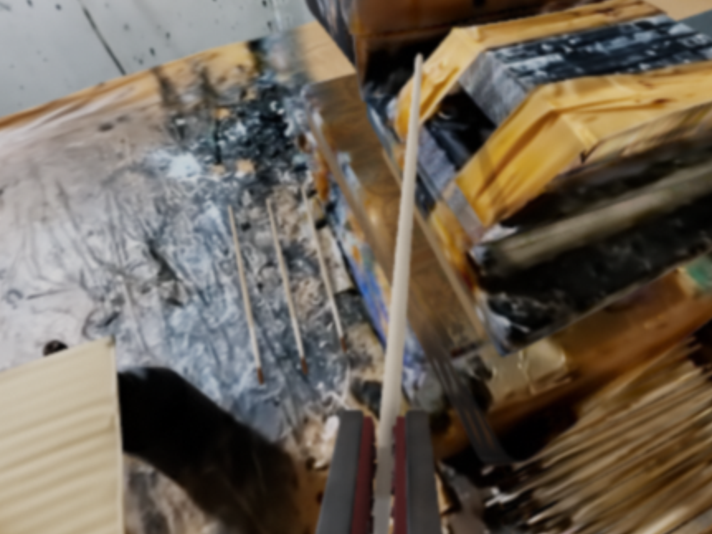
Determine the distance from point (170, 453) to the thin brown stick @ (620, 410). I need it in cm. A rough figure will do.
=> 32 cm
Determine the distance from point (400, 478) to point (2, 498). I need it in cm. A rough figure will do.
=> 16 cm
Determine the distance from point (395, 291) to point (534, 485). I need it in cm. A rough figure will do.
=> 25 cm
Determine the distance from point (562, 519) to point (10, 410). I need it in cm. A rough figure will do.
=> 31 cm
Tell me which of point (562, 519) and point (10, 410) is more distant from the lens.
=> point (562, 519)
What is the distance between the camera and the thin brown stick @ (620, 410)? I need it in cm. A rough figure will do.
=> 31 cm
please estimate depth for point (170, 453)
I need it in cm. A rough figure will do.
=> 30 cm
